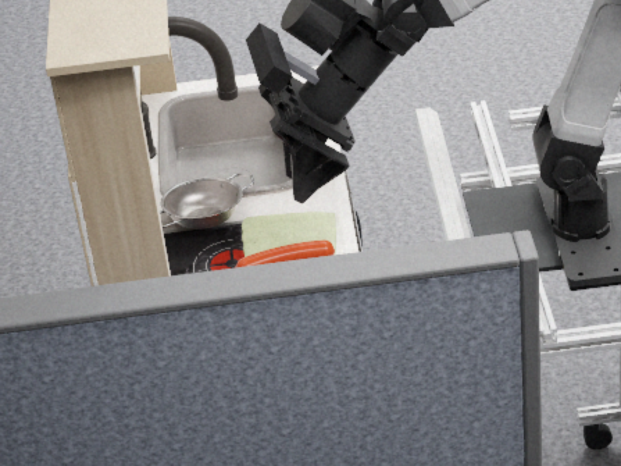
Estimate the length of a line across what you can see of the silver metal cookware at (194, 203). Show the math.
True size ≈ 9.6 cm
Endpoints: (161, 206), (240, 199)
Apparent size = √((240 - 161)² + (206 - 199)²) = 79 px
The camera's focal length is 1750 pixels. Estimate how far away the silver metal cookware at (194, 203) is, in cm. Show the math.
Distance = focal length · true size / apparent size = 1750 · 9.6 / 79 = 212.7 cm
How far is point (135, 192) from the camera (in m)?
1.71
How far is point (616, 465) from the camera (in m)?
2.62
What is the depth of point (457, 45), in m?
3.62
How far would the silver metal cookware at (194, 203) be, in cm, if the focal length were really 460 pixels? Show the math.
Distance = focal length · true size / apparent size = 460 · 9.6 / 79 = 55.9 cm
